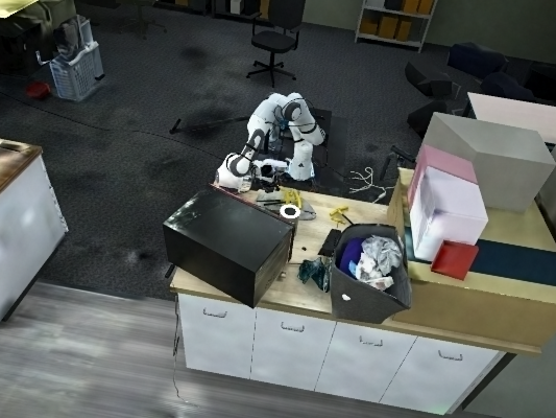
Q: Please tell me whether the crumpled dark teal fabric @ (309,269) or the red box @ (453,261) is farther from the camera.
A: crumpled dark teal fabric
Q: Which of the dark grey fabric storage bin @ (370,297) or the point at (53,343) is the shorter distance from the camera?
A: dark grey fabric storage bin @ (370,297)
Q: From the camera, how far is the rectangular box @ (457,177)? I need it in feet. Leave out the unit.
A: 6
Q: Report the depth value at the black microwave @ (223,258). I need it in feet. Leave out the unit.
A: 6
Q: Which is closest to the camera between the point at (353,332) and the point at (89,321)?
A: point at (353,332)
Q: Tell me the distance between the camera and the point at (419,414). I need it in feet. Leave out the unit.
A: 8
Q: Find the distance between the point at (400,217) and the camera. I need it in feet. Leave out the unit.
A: 7
